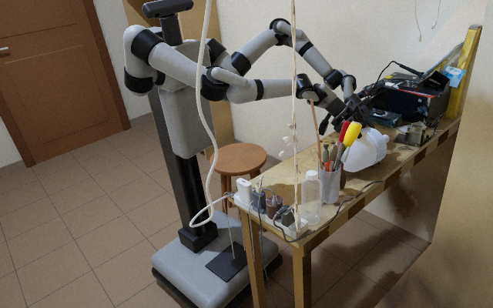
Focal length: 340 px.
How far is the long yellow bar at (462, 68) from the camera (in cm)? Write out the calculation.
Real size ≈ 36.5 cm
Opposite edges: (448, 118), (475, 25)
Apparent size = √((475 − 448)² + (118 − 25)²) = 97 px
Distance = focal length × real size ÷ apparent size = 340 × 36.5 ÷ 97 = 127.9 cm
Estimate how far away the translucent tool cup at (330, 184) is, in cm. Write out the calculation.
Real size ≈ 12.0 cm
Opposite edges: (330, 164), (330, 204)
Apparent size = 204 − 164 = 40 px
Distance = focal length × real size ÷ apparent size = 340 × 12.0 ÷ 40 = 102.0 cm
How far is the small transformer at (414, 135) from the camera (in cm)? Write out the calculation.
Real size ≈ 8.0 cm
Opposite edges: (412, 145), (417, 125)
Apparent size = √((417 − 412)² + (145 − 125)²) = 21 px
Distance = focal length × real size ÷ apparent size = 340 × 8.0 ÷ 21 = 129.5 cm
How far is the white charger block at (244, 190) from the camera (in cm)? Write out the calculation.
Real size ≈ 7.8 cm
Opposite edges: (243, 178), (247, 204)
Apparent size = √((247 − 243)² + (204 − 178)²) = 26 px
Distance = focal length × real size ÷ apparent size = 340 × 7.8 ÷ 26 = 102.0 cm
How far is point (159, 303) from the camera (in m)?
1.66
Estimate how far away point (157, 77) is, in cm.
111.1
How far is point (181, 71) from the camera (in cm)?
96.8
